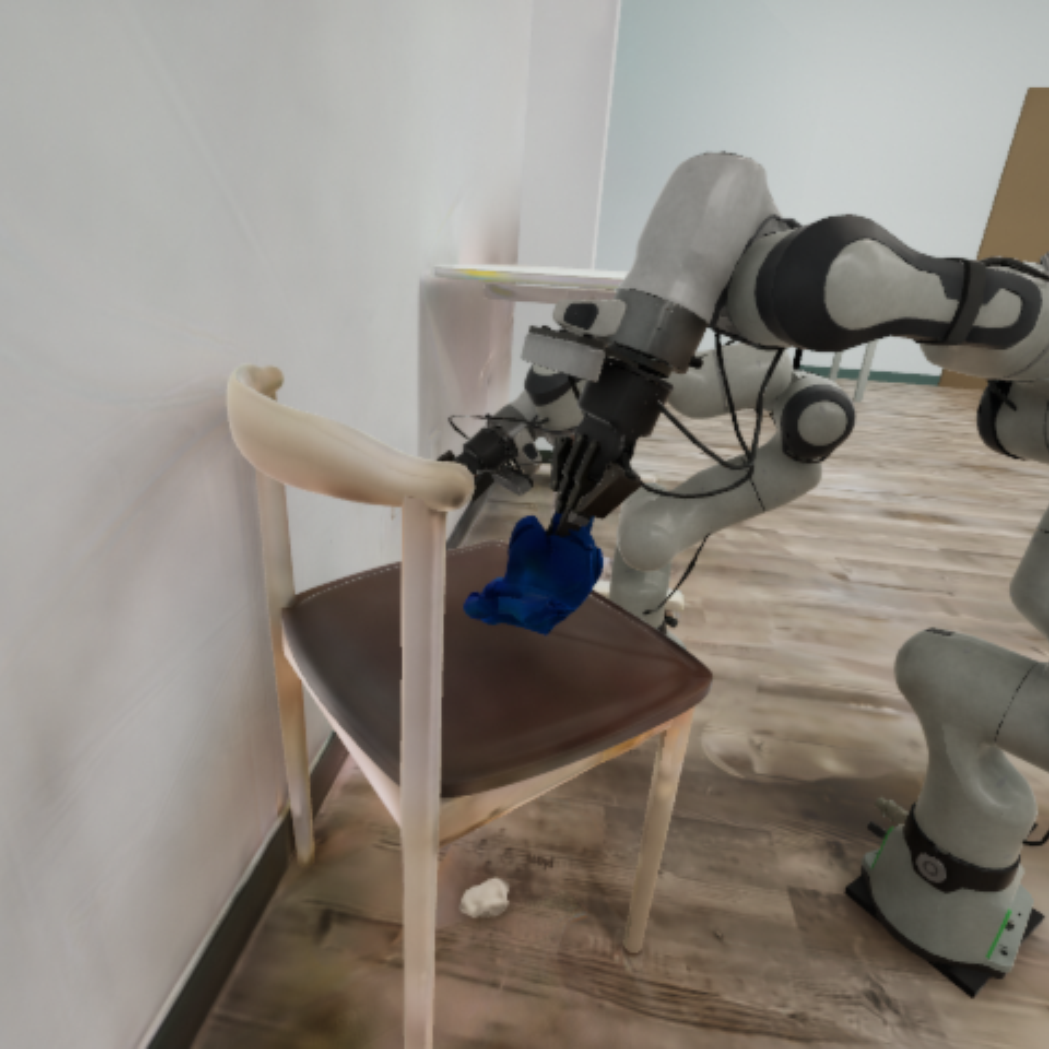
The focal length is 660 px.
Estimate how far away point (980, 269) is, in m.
0.524
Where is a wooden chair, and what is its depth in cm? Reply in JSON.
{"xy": [479, 717], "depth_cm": 57.9}
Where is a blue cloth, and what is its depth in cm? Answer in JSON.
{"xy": [554, 567], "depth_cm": 63.6}
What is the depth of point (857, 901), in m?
0.911
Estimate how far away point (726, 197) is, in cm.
53.9
